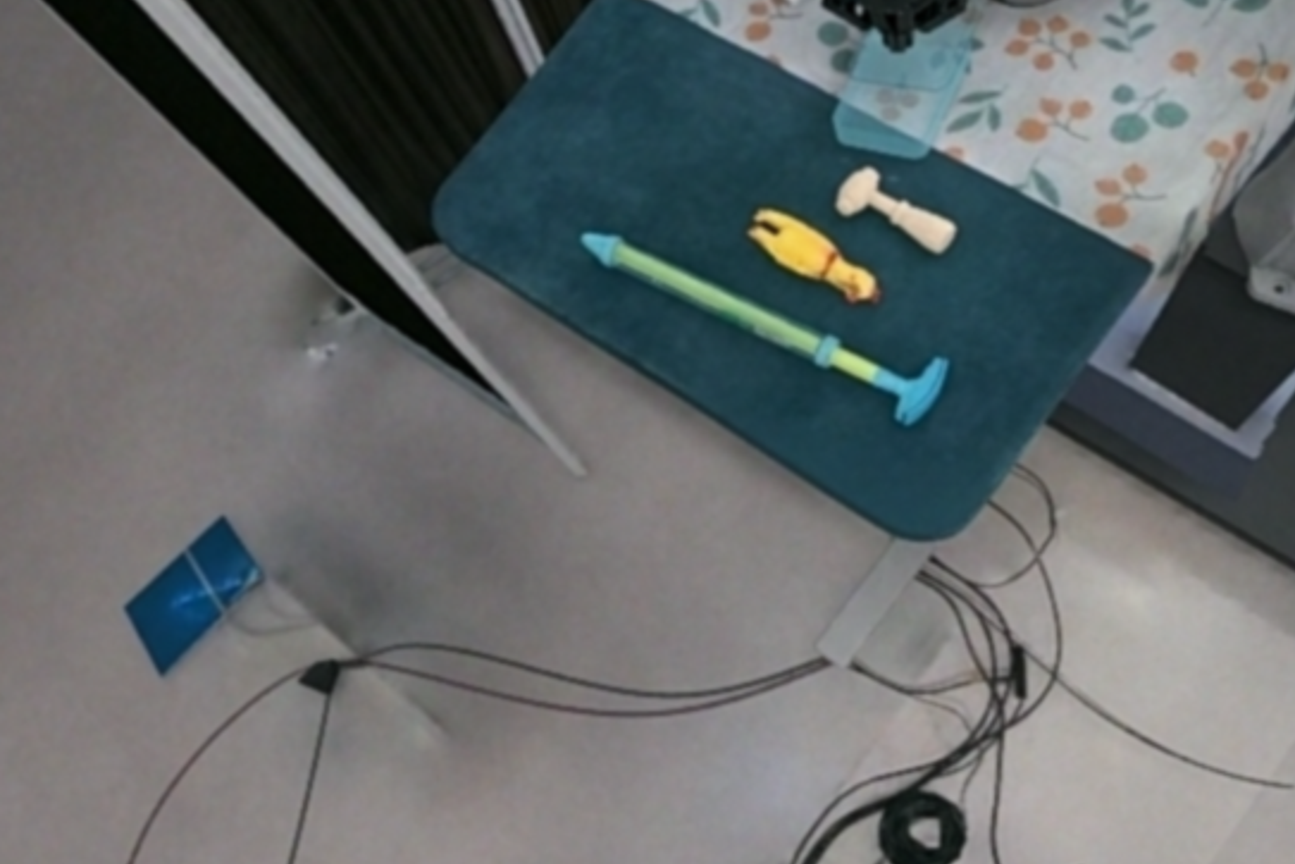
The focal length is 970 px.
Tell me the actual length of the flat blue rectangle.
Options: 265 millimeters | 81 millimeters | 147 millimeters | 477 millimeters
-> 265 millimeters
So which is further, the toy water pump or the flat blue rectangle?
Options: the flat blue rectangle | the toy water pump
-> the flat blue rectangle
